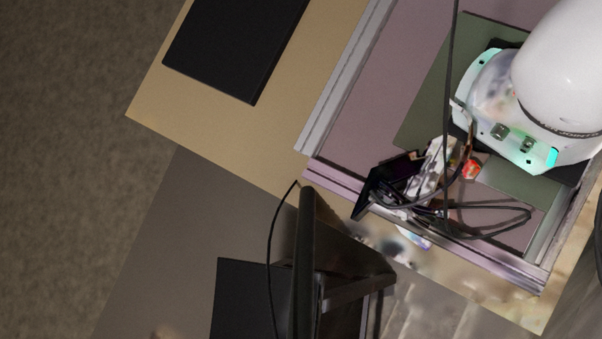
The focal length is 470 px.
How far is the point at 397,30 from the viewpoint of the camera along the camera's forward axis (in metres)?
0.878

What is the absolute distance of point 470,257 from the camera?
73.8cm

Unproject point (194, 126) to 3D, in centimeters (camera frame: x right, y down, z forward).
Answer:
(-22.1, -8.9, 97.0)

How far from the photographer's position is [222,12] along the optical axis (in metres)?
0.977

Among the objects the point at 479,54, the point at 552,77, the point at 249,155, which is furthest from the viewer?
the point at 249,155

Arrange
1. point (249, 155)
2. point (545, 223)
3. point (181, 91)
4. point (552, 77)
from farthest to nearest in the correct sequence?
1. point (181, 91)
2. point (249, 155)
3. point (545, 223)
4. point (552, 77)

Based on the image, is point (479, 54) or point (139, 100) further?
point (139, 100)

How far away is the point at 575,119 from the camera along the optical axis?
38.7cm

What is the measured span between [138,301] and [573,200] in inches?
60.99

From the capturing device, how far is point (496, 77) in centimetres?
67.7

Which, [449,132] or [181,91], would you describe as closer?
[449,132]

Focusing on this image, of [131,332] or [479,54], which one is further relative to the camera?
[131,332]

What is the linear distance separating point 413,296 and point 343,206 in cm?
79.0

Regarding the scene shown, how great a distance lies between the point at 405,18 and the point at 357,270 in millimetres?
925

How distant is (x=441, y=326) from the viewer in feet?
4.796

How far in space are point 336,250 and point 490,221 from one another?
34.55 inches

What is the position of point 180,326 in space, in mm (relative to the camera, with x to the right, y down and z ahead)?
(-440, 573, 1711)

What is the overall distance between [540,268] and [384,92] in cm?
38.5

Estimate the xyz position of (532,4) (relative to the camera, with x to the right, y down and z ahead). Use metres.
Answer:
(0.397, -0.282, 0.816)

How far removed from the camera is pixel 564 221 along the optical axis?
71.0cm

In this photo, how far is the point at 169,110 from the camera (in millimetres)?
996

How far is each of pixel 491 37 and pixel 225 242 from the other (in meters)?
1.208

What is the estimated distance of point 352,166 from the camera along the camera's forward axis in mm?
852
